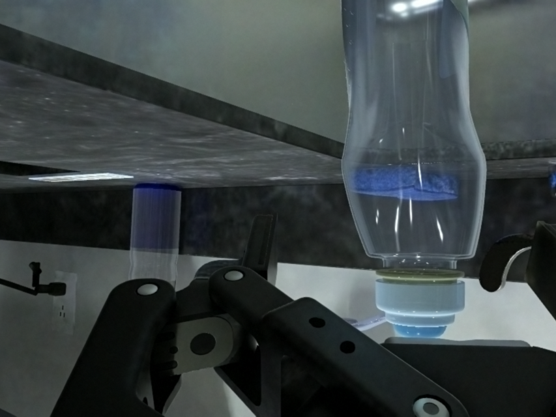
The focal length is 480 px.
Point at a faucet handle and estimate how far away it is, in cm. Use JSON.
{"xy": [487, 279], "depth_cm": 45.6}
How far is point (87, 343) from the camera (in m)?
0.09
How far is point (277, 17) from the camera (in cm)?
31.9
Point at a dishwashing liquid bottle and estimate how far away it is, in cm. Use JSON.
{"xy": [412, 158], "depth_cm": 14.8}
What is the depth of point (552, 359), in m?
0.09
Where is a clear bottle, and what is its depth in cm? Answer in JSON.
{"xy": [154, 221], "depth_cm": 65.5}
